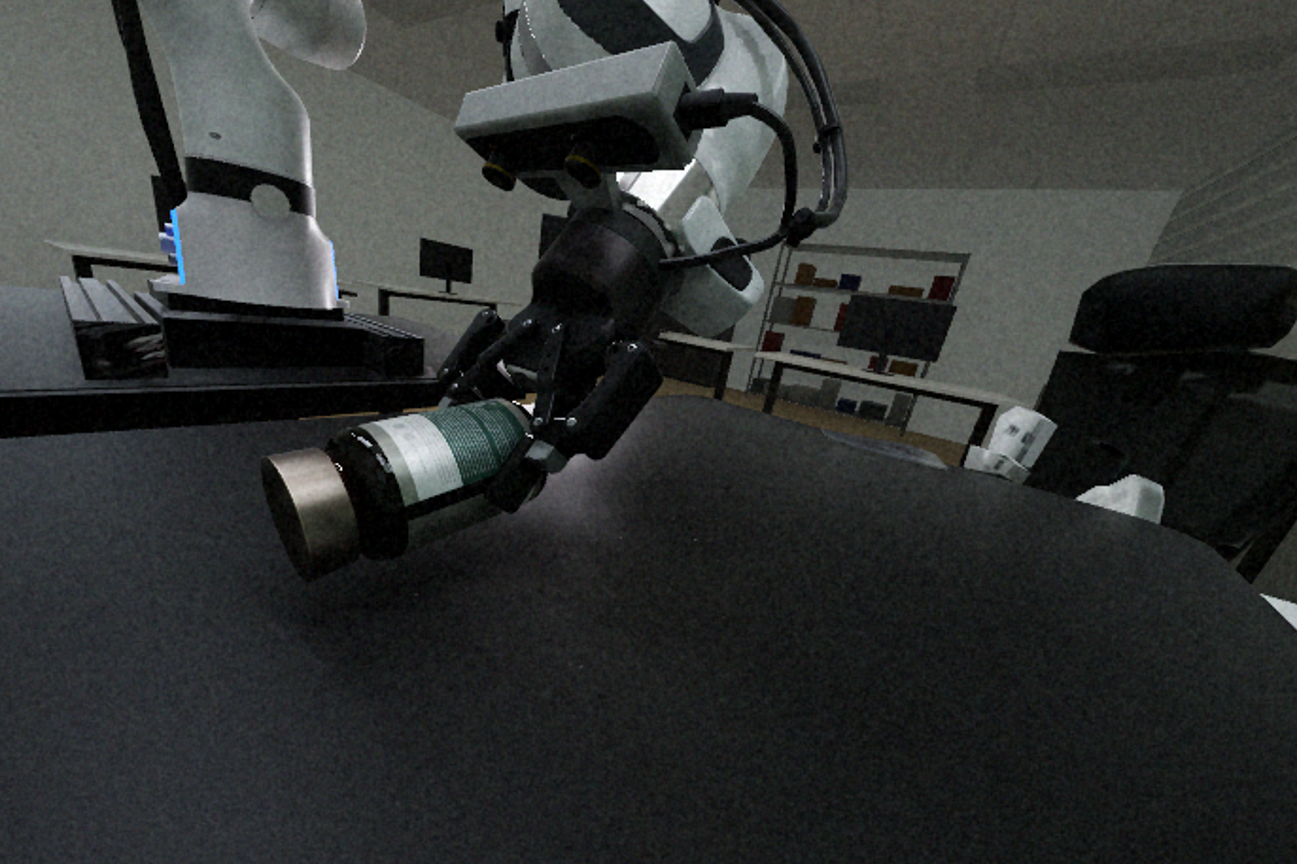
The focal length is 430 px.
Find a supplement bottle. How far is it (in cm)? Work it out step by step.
Pixel: (401, 492)
Edge pixels: (349, 500), (515, 444)
Span in the image = sqrt((515 - 349)^2 + (500 - 444)^2) = 175 px
Actual span ≈ 7.6 cm
Depth = focal length * actual span / span in the image = 430 * 7.6 / 175 = 18.7 cm
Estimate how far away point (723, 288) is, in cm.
26.1
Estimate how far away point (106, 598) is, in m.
0.18
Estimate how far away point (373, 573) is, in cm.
22.6
